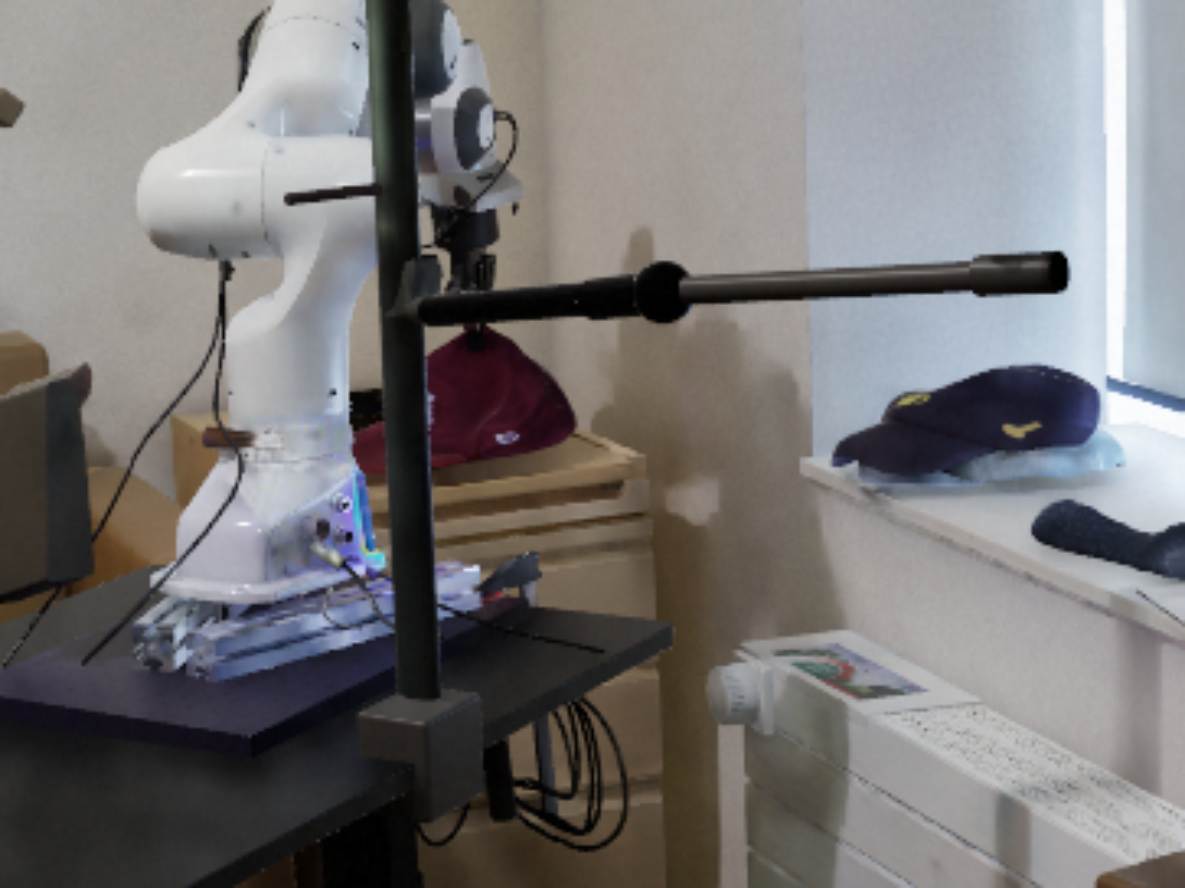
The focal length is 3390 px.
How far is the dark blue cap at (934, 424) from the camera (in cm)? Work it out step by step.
Physical span ≈ 26.2 cm
Edges: (839, 442), (1099, 395)
Apparent span = √((1099 - 839)² + (442 - 395)²) = 264 px
Distance from the camera = focal length · physical span / apparent span = 3390 · 26.2 / 264 = 336.4 cm
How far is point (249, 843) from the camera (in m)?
2.566
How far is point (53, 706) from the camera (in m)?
2.891
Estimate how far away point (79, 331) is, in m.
4.194
